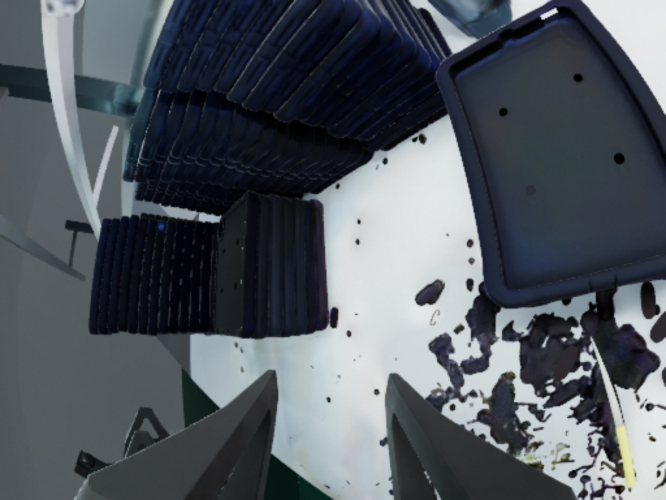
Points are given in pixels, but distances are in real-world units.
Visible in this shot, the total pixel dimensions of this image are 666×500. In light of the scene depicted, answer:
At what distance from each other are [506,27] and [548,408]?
0.997 ft

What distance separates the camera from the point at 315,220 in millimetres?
450

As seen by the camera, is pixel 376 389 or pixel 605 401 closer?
pixel 605 401

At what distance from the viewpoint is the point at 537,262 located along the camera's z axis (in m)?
0.15

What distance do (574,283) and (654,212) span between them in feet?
0.22

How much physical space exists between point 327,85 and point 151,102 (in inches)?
6.99

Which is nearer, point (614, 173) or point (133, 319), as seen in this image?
point (614, 173)

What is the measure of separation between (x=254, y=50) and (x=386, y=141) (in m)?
0.19

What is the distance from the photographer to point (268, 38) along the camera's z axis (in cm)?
20.0

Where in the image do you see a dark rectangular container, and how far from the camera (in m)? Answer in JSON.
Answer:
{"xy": [524, 185], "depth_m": 0.162}

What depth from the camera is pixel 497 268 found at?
0.16m

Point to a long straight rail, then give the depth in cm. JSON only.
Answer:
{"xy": [63, 74], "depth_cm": 19.8}

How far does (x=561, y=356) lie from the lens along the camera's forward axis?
0.18 meters

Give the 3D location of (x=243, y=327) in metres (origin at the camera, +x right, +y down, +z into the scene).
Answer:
(-0.112, 0.097, 0.354)

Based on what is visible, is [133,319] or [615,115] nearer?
[615,115]

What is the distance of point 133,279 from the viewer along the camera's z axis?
0.41m

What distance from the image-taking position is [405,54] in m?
0.23

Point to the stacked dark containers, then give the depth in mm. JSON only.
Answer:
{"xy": [353, 112], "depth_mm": 296}

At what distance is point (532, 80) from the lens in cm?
15.6

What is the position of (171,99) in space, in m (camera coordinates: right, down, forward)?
(-0.166, -0.154, 0.248)
